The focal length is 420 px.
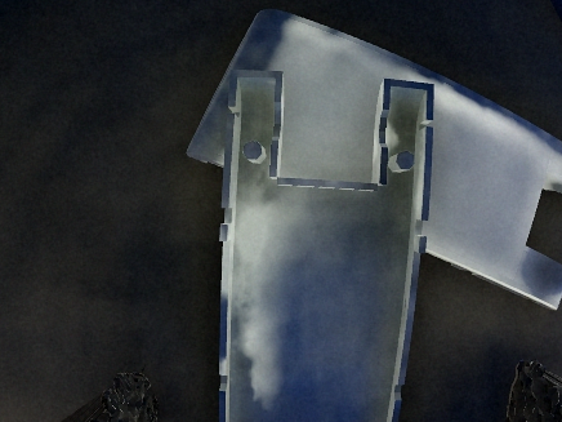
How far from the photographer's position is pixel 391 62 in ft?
0.308

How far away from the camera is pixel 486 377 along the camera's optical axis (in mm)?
96

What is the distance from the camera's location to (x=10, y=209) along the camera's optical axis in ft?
0.331

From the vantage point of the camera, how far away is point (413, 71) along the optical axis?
0.094 metres

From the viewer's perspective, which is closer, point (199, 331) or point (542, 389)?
point (542, 389)

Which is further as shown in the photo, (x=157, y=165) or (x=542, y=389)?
(x=157, y=165)

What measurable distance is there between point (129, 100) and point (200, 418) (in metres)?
0.084

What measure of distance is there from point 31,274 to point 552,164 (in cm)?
14.0

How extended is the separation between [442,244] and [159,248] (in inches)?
2.64

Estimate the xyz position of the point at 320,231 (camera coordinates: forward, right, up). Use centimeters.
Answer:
(8.9, 0.8, -0.4)

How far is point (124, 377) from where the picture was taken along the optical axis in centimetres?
7.6

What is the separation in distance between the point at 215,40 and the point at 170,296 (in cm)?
6.7

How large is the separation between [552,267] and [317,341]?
61mm

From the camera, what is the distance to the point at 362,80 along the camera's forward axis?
0.307 ft

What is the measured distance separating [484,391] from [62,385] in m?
0.113

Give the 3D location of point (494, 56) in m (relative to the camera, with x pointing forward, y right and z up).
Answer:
(0.105, 0.061, 0.045)

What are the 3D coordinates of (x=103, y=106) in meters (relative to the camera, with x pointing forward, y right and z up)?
(0.104, -0.047, 0.028)

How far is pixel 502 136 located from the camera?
3.63 inches

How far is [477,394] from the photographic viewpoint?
0.313ft

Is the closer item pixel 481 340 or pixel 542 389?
pixel 542 389

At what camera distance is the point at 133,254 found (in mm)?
100
